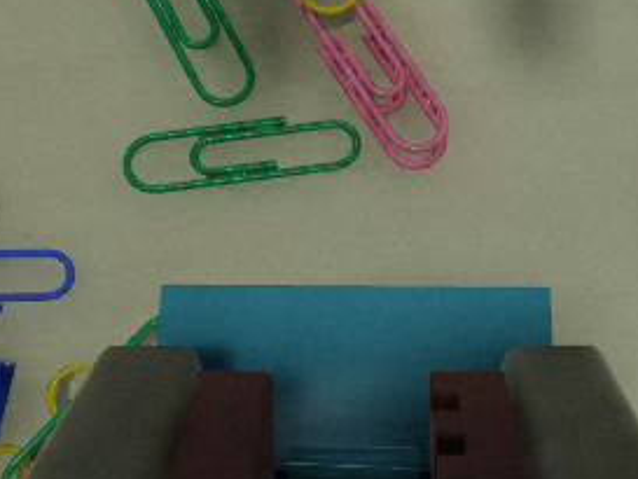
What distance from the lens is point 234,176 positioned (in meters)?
0.241

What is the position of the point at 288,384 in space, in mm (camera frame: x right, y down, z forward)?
(-1, 7, 82)

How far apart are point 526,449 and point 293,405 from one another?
21mm

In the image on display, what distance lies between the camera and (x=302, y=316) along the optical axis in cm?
8.4

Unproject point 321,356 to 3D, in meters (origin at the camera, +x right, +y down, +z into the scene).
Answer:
(0.000, 0.006, 0.083)

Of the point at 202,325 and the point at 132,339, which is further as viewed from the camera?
the point at 132,339

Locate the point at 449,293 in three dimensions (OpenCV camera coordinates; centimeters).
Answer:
(0.6, 0.3, 8.4)

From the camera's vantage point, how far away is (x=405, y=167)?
0.240 m

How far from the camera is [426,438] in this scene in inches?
3.16

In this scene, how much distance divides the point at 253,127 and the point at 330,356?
162 millimetres

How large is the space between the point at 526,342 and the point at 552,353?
0.046 feet

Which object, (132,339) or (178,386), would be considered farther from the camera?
(132,339)

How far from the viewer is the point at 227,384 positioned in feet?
0.224

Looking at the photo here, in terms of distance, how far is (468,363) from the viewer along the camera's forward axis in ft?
0.269

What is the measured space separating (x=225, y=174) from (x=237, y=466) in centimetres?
18.1

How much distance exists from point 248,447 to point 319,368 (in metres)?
0.020

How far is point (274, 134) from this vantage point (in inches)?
9.55

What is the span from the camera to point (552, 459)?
60 mm

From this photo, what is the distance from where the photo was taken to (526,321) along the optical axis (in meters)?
0.083

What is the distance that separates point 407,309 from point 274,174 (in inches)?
6.20
